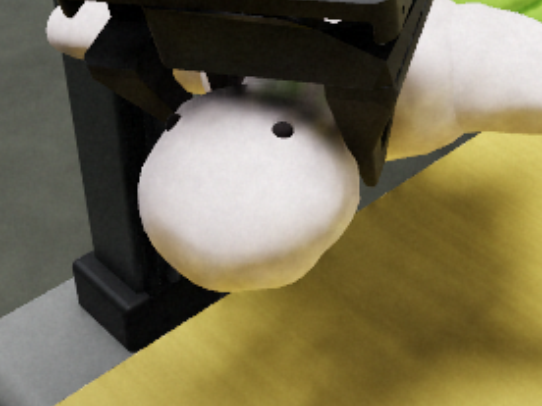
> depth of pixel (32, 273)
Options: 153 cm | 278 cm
153 cm
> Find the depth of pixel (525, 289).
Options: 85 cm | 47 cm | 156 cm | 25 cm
47 cm
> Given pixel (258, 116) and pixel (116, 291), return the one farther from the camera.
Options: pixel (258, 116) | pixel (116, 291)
pixel (116, 291)
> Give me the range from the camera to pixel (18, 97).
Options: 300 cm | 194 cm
194 cm
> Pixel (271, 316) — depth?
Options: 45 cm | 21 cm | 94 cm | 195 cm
45 cm
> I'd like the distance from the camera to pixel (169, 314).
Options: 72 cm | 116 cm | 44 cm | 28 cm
116 cm
